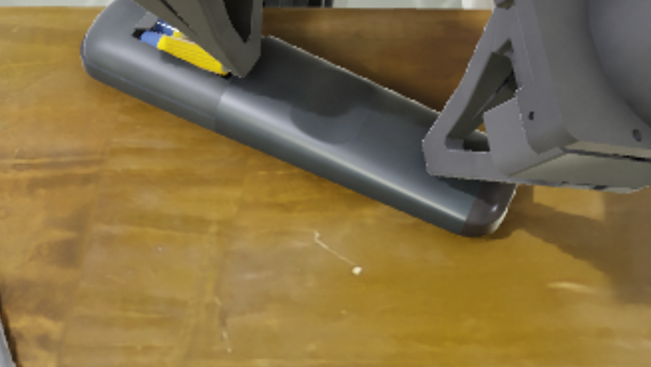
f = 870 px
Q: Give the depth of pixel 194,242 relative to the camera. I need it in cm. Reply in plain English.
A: The camera is separated from pixel 194,242 by 34.6 cm.
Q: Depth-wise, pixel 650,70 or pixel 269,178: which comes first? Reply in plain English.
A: Between pixel 650,70 and pixel 269,178, the one that comes first in depth is pixel 650,70.
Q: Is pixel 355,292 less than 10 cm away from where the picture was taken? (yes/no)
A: no
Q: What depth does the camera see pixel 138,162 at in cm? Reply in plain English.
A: As far as I can tell, pixel 138,162 is 36.5 cm from the camera.
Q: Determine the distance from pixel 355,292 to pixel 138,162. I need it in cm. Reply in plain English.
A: The direct distance between pixel 355,292 and pixel 138,162 works out to 10.6 cm.
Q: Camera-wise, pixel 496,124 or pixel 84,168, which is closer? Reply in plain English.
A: From the camera's viewpoint, the closer of pixel 496,124 and pixel 84,168 is pixel 496,124.
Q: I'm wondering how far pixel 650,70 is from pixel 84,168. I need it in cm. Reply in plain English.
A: The 3D distance between pixel 84,168 and pixel 650,70 comes to 22.3 cm.
